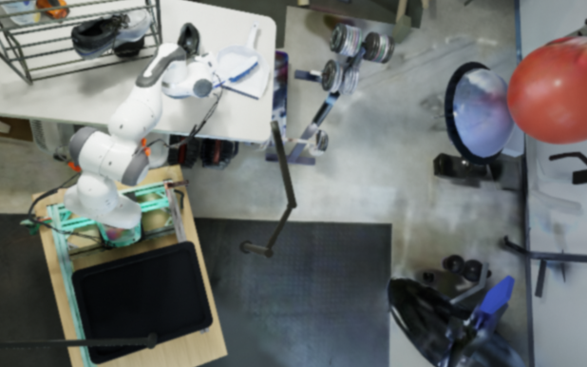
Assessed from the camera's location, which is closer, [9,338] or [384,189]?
[9,338]

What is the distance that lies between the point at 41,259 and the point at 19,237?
0.169m

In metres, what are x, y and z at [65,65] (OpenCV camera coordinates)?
(-0.935, -0.484, 1.664)

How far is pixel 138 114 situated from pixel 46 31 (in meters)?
0.866

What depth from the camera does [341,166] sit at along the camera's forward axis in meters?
2.910

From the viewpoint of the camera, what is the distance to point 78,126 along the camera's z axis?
6.702 feet

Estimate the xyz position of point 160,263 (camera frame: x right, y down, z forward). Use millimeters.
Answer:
(-547, 330, 1646)

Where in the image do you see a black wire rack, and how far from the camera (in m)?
(147,3), 1.625 m

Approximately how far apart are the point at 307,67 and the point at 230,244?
137.7cm

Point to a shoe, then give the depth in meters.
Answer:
(105,35), 1.389 meters

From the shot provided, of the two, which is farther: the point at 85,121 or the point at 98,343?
the point at 85,121

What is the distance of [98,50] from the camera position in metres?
1.440

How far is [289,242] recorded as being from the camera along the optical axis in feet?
8.983

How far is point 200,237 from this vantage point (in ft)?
8.441

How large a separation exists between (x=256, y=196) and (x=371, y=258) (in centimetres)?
96.0

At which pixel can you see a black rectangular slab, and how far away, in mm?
[131,281], 1609 mm

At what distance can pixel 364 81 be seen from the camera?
3.030 m

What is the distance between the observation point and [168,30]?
1.795 m

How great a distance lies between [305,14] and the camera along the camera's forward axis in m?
2.941

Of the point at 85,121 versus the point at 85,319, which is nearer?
the point at 85,319

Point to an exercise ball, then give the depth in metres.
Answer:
(582, 107), 1.947 metres
